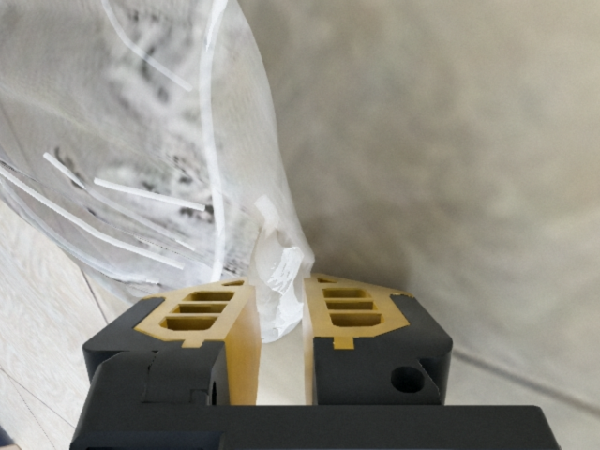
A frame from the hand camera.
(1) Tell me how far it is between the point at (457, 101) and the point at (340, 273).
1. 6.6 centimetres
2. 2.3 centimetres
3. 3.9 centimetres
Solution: 1
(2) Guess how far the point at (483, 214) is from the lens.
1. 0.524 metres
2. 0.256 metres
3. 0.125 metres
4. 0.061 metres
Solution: 3
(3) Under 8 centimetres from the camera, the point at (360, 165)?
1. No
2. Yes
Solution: 1
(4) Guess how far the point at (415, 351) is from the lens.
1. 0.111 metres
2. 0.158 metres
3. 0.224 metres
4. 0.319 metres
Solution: 1
